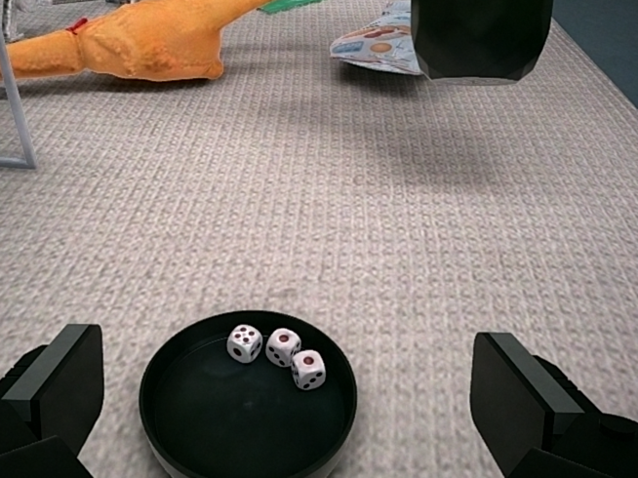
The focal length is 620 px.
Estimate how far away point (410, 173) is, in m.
0.394
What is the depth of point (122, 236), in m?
0.339
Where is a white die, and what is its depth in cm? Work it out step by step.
Location: (308, 378)
Endpoints: (303, 351), (312, 388)
Apparent size = sqrt((312 - 303)^2 + (388 - 351)^2) = 38 px
Physical size ≈ 1.5 cm
Distance = focal length * physical size / apparent size = 620 * 1.5 / 38 = 24.5 cm
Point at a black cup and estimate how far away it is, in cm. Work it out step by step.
Location: (495, 31)
Endpoints: (410, 6), (552, 16)
Apparent size = sqrt((552 - 410)^2 + (16 - 6)^2) = 142 px
Physical size ≈ 7.2 cm
Distance = focal length * physical size / apparent size = 620 * 7.2 / 142 = 31.4 cm
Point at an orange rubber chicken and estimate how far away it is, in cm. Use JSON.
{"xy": [167, 54], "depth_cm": 47.3}
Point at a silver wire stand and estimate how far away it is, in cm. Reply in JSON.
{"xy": [27, 3], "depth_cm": 57.6}
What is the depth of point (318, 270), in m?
0.316
